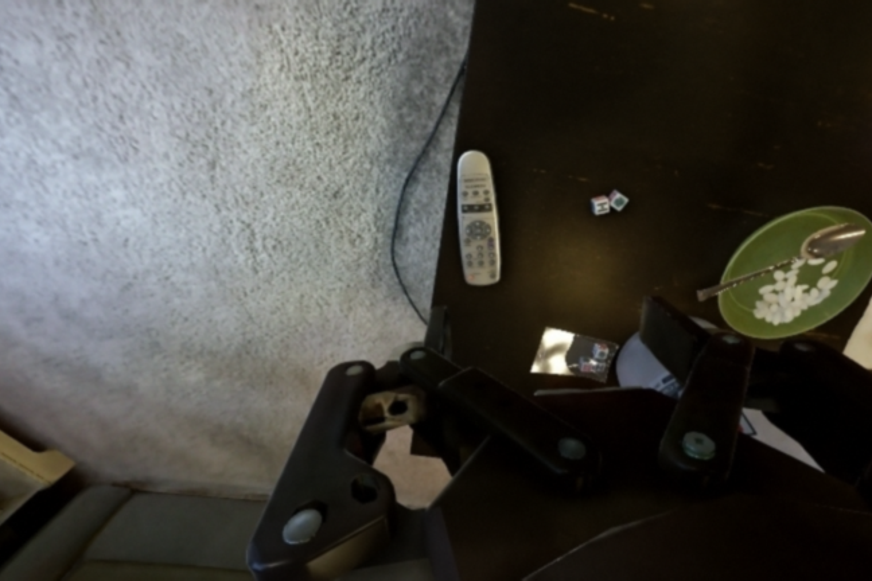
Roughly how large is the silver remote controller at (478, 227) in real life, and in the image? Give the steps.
Real size ≈ 16.5 cm
Edge pixels: (473, 149), (482, 285)
Size in pixels = sqrt((482 - 473)^2 + (285 - 149)^2) = 136 px
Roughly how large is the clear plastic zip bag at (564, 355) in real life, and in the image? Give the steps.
Real size ≈ 10.8 cm
Edge pixels: (538, 349), (609, 366)
Size in pixels = sqrt((609 - 538)^2 + (366 - 349)^2) = 73 px
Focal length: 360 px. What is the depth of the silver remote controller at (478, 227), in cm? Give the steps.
Depth = focal length * real size / size in pixels = 360 * 16.5 / 136 = 43.7 cm
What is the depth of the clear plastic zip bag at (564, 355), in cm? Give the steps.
Depth = focal length * real size / size in pixels = 360 * 10.8 / 73 = 53.3 cm
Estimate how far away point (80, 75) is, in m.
0.708
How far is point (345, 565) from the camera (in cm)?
6.2
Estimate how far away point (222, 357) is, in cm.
104.8
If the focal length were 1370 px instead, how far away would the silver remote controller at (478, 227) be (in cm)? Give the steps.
Depth = focal length * real size / size in pixels = 1370 * 16.5 / 136 = 166.2 cm
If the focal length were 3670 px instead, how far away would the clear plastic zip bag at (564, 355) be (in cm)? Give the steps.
Depth = focal length * real size / size in pixels = 3670 * 10.8 / 73 = 543.0 cm
